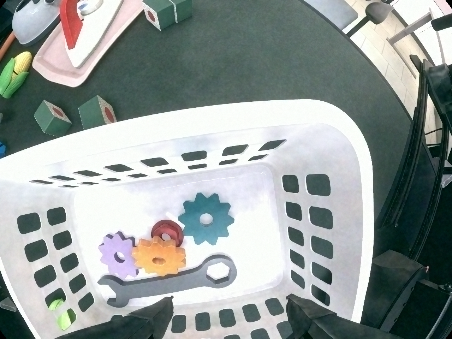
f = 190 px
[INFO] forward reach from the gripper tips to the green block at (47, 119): 6 cm
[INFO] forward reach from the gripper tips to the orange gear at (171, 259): 7 cm
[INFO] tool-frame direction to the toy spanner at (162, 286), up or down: down
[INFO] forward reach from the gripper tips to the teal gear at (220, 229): 9 cm
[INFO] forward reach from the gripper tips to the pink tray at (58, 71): 9 cm
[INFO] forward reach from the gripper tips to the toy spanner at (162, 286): 7 cm
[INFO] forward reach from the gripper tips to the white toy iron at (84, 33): 8 cm
